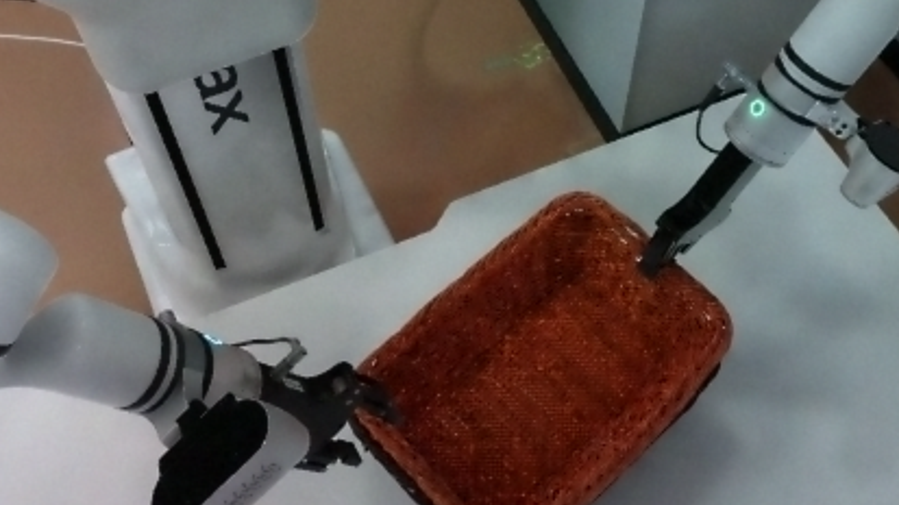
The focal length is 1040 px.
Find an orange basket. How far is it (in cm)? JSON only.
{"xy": [664, 386], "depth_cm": 90.7}
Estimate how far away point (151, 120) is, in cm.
119.3
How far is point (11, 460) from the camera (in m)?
0.979
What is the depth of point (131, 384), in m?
0.587
